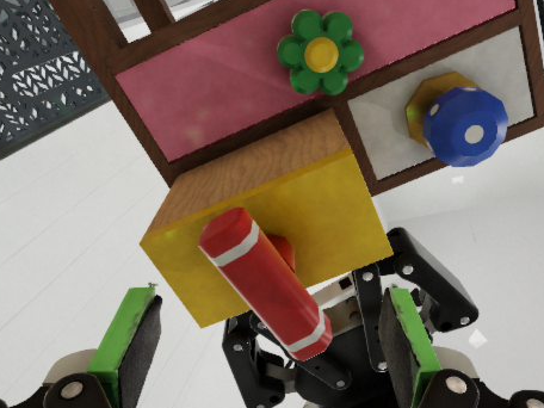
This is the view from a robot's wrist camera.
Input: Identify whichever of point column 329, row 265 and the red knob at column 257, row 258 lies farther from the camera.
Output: Farther: point column 329, row 265
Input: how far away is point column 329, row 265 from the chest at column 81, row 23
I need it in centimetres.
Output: I get 16.6 centimetres.
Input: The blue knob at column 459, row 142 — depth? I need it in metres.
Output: It's roughly 0.188 metres from the lens.
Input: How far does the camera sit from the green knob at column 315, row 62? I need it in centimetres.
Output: Maybe 17.9 centimetres.
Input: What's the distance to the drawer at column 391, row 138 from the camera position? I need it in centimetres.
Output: I'd say 22.9 centimetres.
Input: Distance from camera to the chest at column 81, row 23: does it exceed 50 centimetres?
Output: No.
